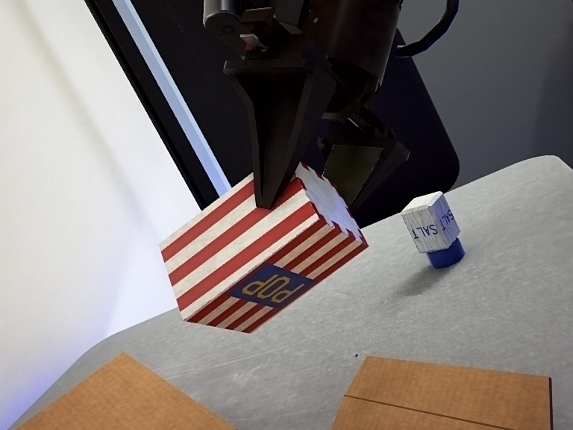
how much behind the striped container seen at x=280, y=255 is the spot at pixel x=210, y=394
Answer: 0.264 m
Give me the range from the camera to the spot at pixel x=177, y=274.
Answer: 0.344 m
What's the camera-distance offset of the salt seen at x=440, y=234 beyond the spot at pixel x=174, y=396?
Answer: 0.122 m
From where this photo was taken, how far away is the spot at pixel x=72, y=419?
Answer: 0.445 m
